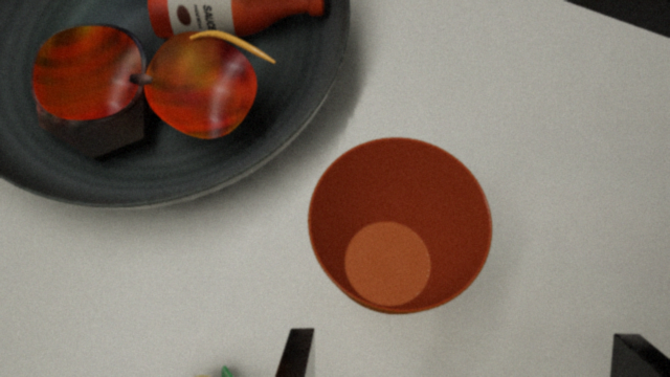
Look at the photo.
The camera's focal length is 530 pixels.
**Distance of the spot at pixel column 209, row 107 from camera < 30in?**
Yes

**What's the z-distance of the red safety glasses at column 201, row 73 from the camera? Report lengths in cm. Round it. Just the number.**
30

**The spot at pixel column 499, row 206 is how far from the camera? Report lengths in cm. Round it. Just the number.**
31

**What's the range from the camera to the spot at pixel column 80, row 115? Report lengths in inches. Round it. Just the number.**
12

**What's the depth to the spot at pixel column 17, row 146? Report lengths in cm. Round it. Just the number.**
31

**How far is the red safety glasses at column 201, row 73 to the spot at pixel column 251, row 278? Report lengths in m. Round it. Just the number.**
0.12

